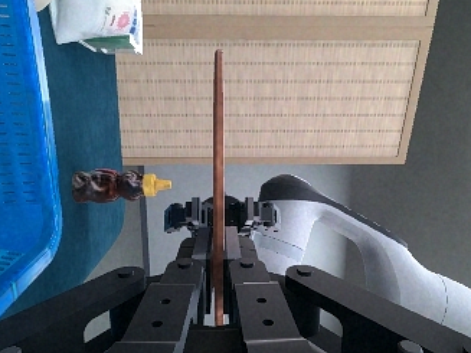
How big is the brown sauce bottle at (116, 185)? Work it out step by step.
Actual size ≈ 11.6 cm
Edge pixels: (72, 185), (142, 185)
Apparent size = 142 − 72 = 70 px
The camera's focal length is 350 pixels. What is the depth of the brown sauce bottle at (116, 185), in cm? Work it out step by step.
Depth = focal length × actual size ÷ apparent size = 350 × 11.6 ÷ 70 = 58.0 cm
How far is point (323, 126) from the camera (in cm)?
130.6
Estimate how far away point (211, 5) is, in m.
1.14
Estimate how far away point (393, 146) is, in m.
1.35
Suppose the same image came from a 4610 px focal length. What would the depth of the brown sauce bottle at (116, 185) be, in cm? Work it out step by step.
Depth = focal length × actual size ÷ apparent size = 4610 × 11.6 ÷ 70 = 763.9 cm
